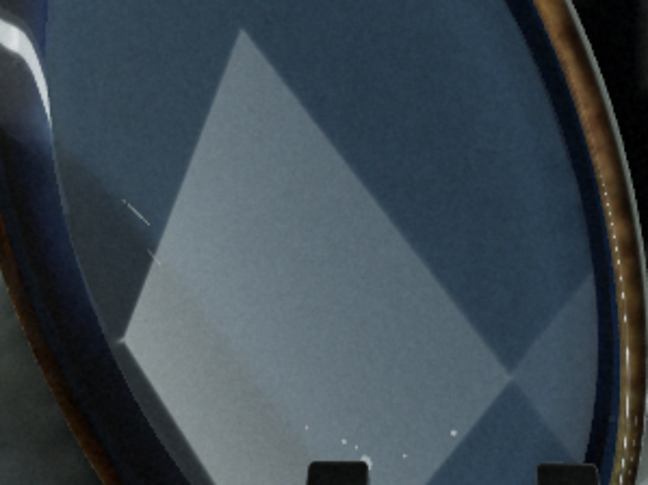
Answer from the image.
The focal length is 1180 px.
At what distance from the camera does pixel x=623, y=202 appear? Use millimeters. Format: JSON
Answer:
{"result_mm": 174}
What's the straight distance from pixel x=148, y=481 over to pixel x=74, y=356? Use millimeters. Format: JSON
Answer:
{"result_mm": 43}
What's the distance from my viewpoint to pixel x=33, y=291? Use millimeters. Format: JSON
Answer:
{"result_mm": 351}
Quick check: how far is pixel x=610, y=481 from pixel x=623, y=202? Use millimeters. Format: JSON
Answer:
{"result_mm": 51}
please estimate depth for pixel x=18, y=434
Use millimeters. Format: JSON
Answer:
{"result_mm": 358}
Quick sanity check: pixel x=74, y=356 more than 490 millimetres out from the camera? Format: JSON
Answer:
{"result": false}
How far off is pixel x=35, y=204 from whoever took this picture? Use millimeters. Format: JSON
Answer:
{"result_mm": 344}
How much farther than pixel x=610, y=481 is pixel x=148, y=481 from the camera? Use millimeters. Format: JSON
Answer:
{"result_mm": 142}
